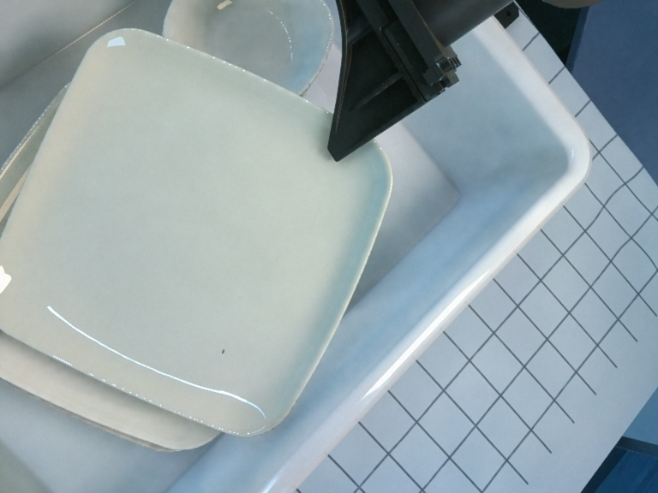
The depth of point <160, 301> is 41.1 cm.
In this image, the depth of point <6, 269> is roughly 39.6 cm.
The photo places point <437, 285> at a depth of 42.4 cm.
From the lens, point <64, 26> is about 46.5 cm away.
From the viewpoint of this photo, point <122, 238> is 40.9 cm away.
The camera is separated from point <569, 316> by 60.2 cm.
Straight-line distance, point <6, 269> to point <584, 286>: 54.4 cm.
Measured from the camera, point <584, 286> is 61.2 cm away.
